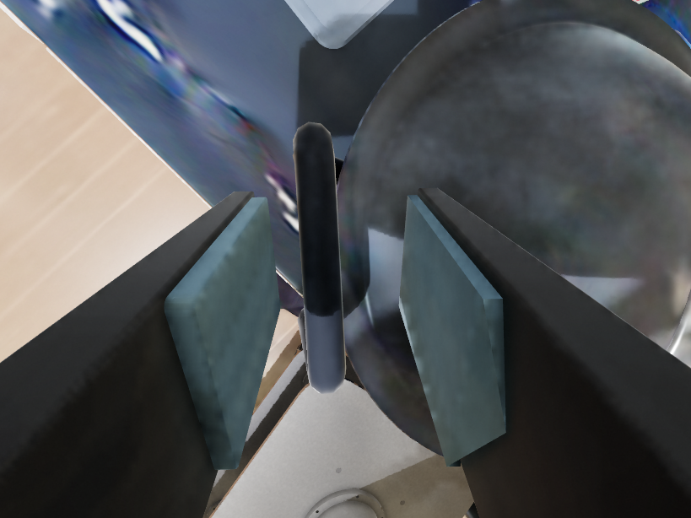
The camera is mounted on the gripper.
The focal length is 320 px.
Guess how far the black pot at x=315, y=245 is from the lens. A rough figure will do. 3 inches
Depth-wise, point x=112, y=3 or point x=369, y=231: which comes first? point x=369, y=231
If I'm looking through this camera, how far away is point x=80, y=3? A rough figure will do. 6 inches
